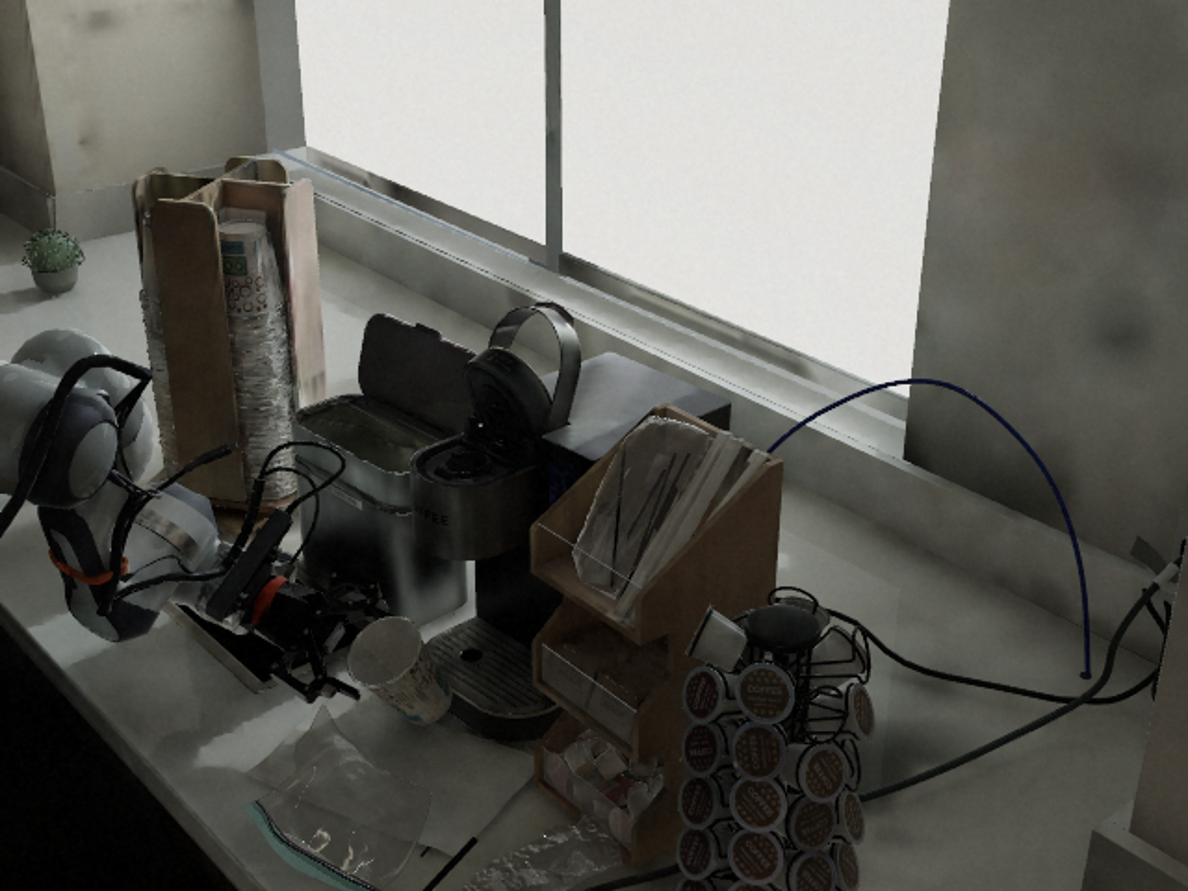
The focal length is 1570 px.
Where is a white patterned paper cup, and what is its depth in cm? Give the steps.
Position in the image: (398, 658)
Edge pixels: (369, 624), (423, 725)
Span in pixels = sqrt((423 - 369)^2 + (725 - 624)^2) = 115 px
Actual span ≈ 13.2 cm
Depth = focal length * actual span / span in pixels = 1570 * 13.2 / 115 = 180.2 cm
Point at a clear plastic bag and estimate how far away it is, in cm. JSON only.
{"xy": [576, 862], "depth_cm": 155.1}
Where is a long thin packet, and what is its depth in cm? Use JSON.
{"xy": [706, 496], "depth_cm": 149.2}
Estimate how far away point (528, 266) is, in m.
2.828
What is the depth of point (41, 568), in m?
2.074
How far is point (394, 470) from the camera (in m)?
2.026
